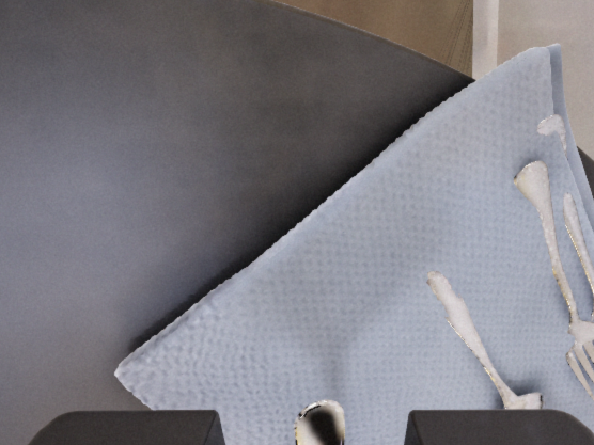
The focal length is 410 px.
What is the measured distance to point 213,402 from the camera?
0.179 metres

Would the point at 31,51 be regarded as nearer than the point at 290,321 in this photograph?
Yes

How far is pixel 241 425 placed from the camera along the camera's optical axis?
0.617 feet

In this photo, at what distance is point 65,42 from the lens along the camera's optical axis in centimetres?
13.1

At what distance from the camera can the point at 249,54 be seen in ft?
0.478

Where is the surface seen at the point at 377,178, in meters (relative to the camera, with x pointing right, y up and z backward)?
(0.033, 0.018, -0.160)

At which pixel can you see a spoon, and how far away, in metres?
[327,429], 0.130 metres

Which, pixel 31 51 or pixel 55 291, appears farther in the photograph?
pixel 55 291

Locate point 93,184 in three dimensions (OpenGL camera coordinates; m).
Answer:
(-0.072, 0.014, -0.150)

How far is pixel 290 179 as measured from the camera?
167mm

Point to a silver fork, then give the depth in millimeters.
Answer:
(580, 244), 203 millimeters

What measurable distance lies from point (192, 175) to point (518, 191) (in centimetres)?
14.4

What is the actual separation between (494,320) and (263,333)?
122 mm

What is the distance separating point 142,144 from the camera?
0.148 m

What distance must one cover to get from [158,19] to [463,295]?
174mm

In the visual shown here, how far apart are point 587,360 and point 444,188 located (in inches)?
6.32

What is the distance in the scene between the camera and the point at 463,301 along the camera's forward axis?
7.74 inches

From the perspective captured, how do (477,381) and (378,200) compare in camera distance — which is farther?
(477,381)

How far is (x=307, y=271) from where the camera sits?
0.168 meters
